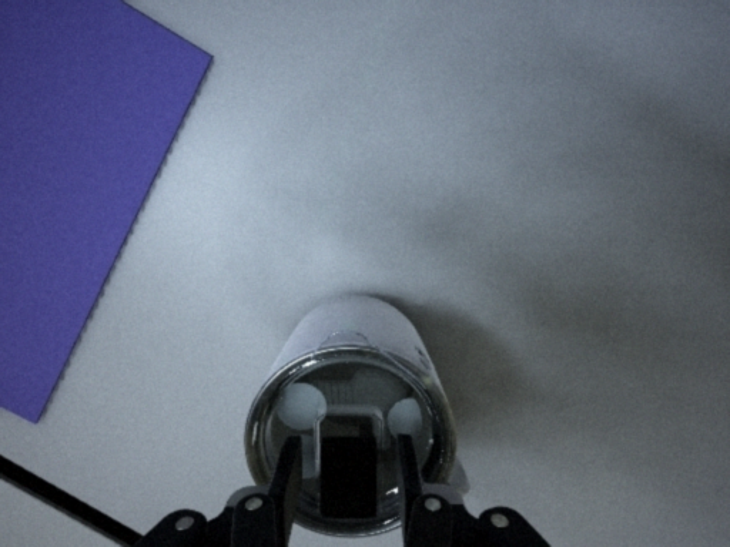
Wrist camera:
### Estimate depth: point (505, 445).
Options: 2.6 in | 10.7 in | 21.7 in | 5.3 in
10.7 in

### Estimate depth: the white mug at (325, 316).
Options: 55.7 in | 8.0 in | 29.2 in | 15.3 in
8.0 in

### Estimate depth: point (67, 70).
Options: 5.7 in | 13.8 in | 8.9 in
8.9 in

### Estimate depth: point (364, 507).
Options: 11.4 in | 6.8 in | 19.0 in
6.8 in

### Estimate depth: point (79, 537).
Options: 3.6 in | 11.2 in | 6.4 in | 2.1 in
11.2 in

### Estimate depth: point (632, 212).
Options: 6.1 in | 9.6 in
9.6 in

